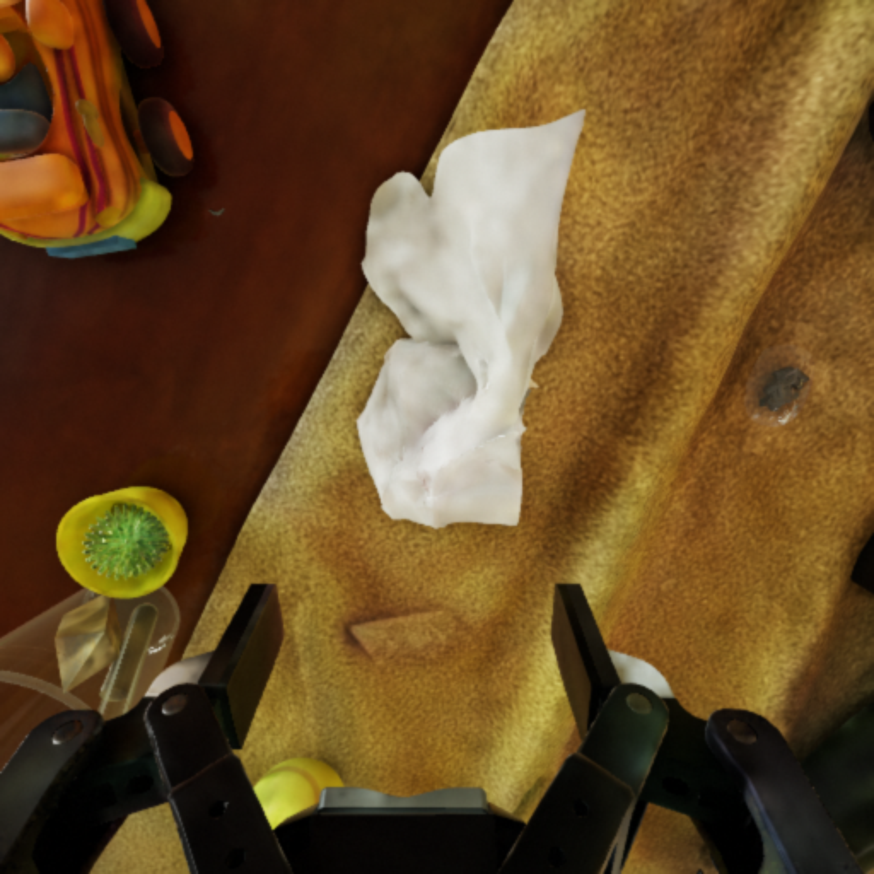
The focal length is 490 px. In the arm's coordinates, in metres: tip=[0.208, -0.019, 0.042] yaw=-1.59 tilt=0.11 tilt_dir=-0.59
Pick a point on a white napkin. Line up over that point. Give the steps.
White napkin: at (453, 432)
Going straight down, the gripper lands at: (414, 489)
Offset right in the image: about 0.018 m
Offset up in the image: about 0.029 m
Image right, in the arm's axes = (cos(yaw), sin(yaw)) = (cos(-1.59), sin(-1.59)) = (-0.019, -1.000)
Image up, in the arm's axes = (-sin(yaw), cos(yaw)) = (1.000, -0.019)
Move = offset right * image right + offset up * image up = 0.018 * (-0.019, -1.000) + 0.029 * (1.000, -0.019) = (0.029, -0.019) m
Target = tip + move = (0.208, -0.019) + (0.029, -0.019) = (0.237, -0.038) m
Distance to move = sqrt(0.029^2 + (-0.019)^2) = 0.035 m
Lined up to begin with (within 0.02 m)? 0.035 >= 0.02, so no
